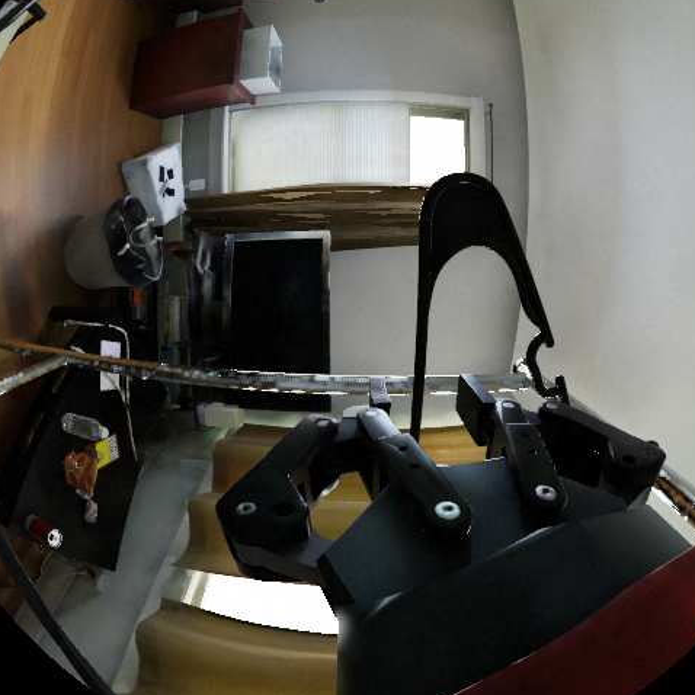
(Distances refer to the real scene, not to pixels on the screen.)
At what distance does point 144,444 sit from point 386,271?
5.484 ft

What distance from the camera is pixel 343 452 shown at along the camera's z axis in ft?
0.373

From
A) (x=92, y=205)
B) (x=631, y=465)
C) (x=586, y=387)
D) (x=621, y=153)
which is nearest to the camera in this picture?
(x=631, y=465)

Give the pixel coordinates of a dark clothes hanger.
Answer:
[484, 220]

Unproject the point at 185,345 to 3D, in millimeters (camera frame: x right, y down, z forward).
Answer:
(-894, 8, 1647)

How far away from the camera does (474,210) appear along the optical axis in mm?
138

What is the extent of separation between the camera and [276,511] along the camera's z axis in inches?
2.95

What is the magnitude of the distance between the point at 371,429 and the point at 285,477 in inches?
1.40

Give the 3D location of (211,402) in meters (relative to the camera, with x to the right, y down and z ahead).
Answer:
(-0.784, 0.329, 1.763)

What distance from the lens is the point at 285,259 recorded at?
1687mm

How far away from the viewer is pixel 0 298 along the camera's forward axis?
2.409 ft

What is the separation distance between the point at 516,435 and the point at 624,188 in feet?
5.798

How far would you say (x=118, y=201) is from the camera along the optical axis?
104.3 cm

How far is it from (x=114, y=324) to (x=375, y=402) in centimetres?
127.7

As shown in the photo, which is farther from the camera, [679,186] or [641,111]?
[641,111]

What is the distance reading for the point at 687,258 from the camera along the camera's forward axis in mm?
739

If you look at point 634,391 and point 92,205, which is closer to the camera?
point 634,391

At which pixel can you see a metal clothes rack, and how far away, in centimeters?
(215, 377), 42.2 centimeters

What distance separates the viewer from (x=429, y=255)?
14.4cm
